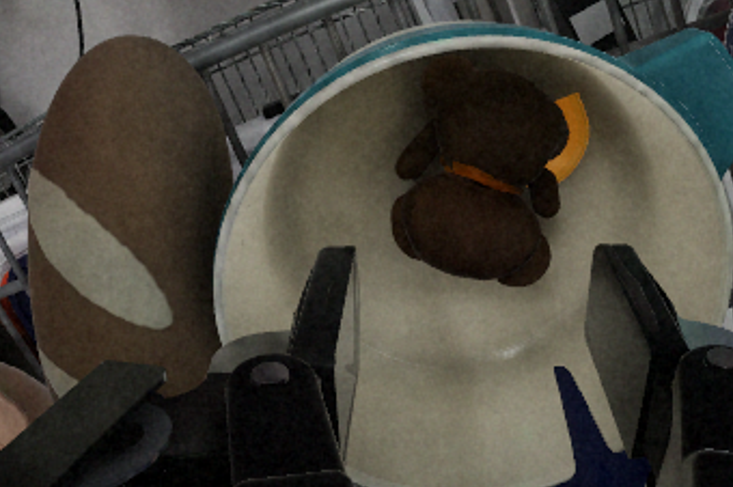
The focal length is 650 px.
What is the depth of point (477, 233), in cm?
16.3
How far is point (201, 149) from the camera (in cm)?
14.6
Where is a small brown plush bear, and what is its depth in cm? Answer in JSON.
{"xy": [507, 117], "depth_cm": 15.9}
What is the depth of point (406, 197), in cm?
17.2
